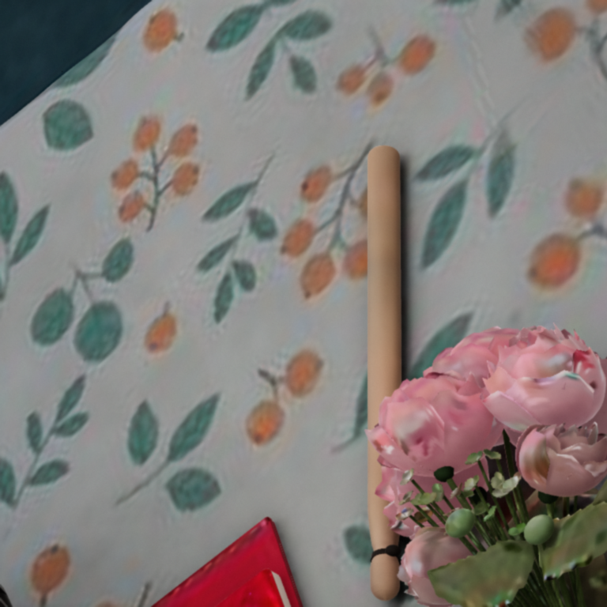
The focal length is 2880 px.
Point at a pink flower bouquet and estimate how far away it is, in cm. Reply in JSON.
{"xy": [566, 399], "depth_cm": 115.5}
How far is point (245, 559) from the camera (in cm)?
131.2
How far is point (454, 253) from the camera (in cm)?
132.3
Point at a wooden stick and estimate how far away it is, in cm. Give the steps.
Position in the image: (384, 308)
Endpoints: (367, 287), (400, 287)
Size in the image = 400 - 367 = 33 px
Actual size ≈ 1.5 cm
Distance from the camera = focal length · actual size / size in the image = 2880 · 1.5 / 33 = 130.9 cm
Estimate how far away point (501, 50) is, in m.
1.363
